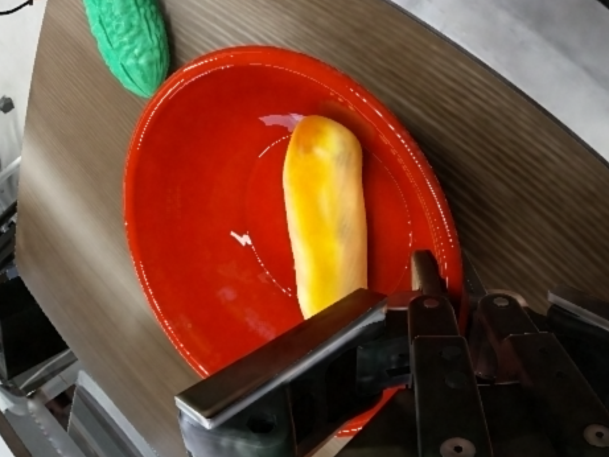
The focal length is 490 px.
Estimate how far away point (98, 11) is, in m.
0.226
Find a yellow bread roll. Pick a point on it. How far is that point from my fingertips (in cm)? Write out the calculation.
Where the fingertips would meet: pixel (438, 274), depth ≈ 17.1 cm
Yellow bread roll: pixel (325, 275), depth ≈ 19.7 cm
Forward = object depth − fingertip depth = 19.7 − 17.1 = 2.6 cm
Right of the fingertips ≈ -4.0 cm
Down from the fingertips ≈ 0.2 cm
Distance = √(forward² + right² + down²) = √(2.6² + (-4.0)² + 0.2²) = 4.8 cm
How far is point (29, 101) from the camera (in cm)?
37.0
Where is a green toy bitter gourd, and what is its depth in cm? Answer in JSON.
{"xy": [131, 46], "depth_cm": 23.3}
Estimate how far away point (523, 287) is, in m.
0.199
